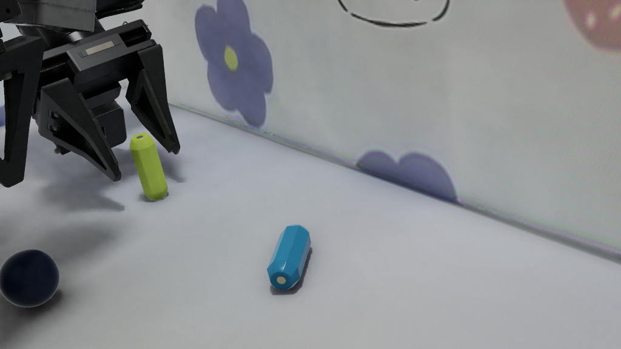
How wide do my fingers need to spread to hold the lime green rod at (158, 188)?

It's about 18 mm across.

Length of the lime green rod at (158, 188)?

I'd put the lime green rod at (158, 188) at 53 mm.

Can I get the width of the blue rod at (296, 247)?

It measures about 20 mm.

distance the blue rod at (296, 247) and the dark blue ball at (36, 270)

Just about 158 mm.

